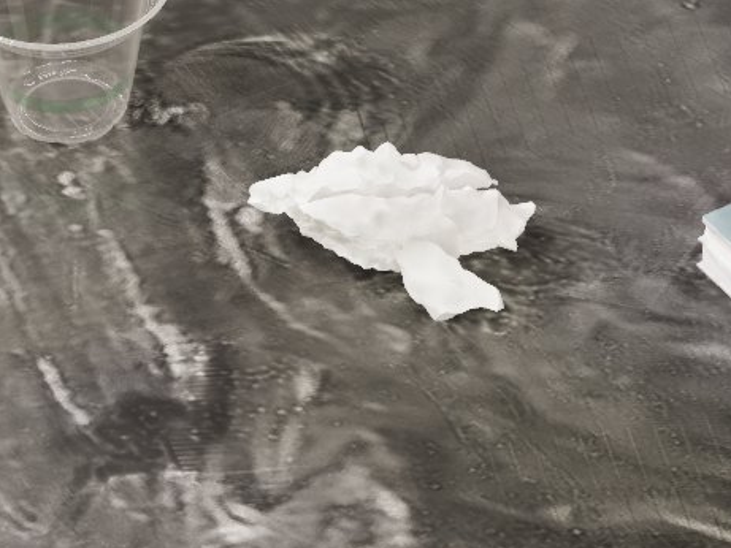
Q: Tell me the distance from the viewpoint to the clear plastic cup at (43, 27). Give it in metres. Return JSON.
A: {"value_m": 2.1}
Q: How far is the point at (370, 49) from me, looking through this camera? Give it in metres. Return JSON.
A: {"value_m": 2.1}
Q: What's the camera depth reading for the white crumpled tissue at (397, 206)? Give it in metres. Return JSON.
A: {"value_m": 2.0}
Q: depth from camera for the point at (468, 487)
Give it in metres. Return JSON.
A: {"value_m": 1.9}
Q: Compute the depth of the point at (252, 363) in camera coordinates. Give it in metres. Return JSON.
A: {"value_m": 1.9}
